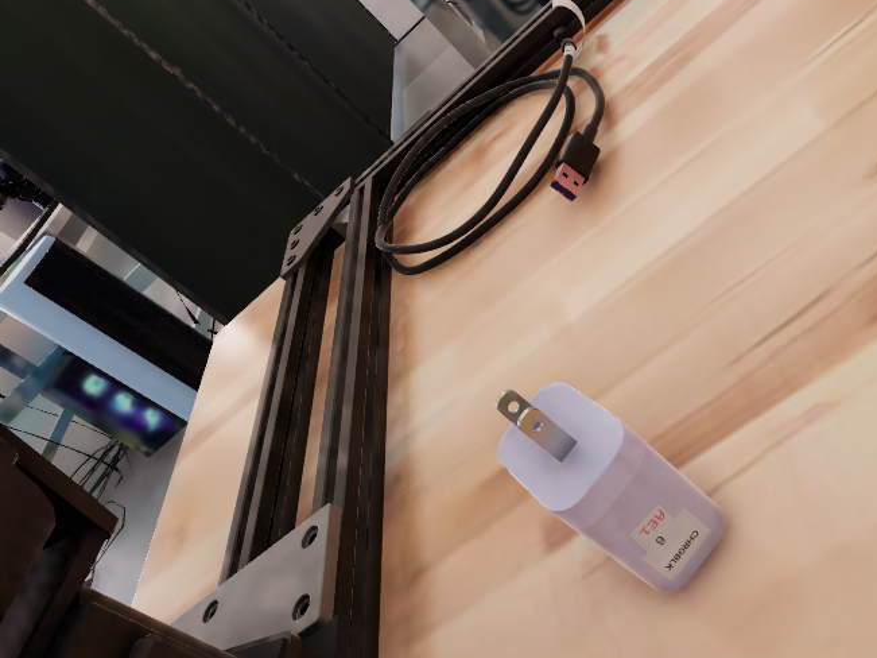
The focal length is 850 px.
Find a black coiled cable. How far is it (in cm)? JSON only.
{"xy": [573, 175], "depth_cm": 36.5}
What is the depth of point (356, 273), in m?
0.449
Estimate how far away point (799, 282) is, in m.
0.249
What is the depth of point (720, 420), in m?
0.237
